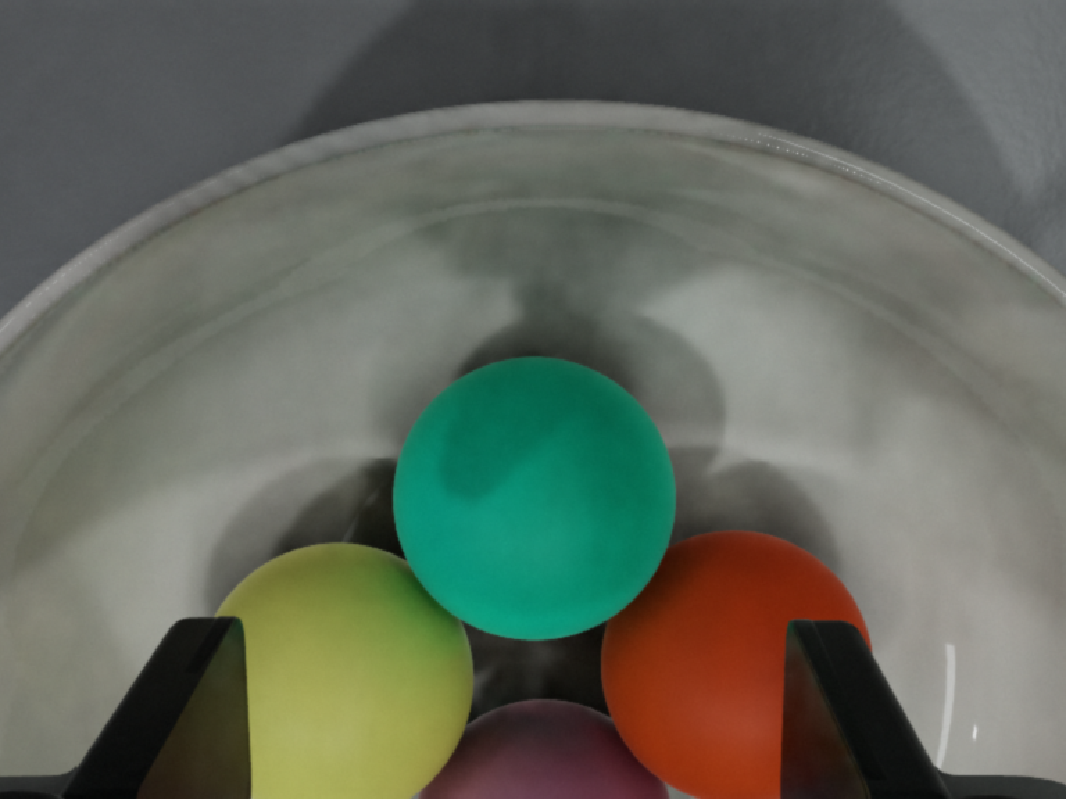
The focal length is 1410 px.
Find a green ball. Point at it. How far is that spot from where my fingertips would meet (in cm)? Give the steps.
Where the fingertips would meet: pixel (518, 702), depth: about 14.3 cm
Green ball: pixel (522, 458), depth: about 18.1 cm
Forward = object depth - fingertip depth = 18.1 - 14.3 = 3.8 cm
Right of the fingertips: about 0.0 cm
Down from the fingertips: about -2.3 cm
Straight-line distance = sqrt(forward^2 + right^2 + down^2) = sqrt(3.8^2 + 0.0^2 + (-2.3)^2) = 4.4 cm
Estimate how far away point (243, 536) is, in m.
0.216
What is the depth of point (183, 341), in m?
0.189
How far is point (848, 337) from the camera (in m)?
0.198
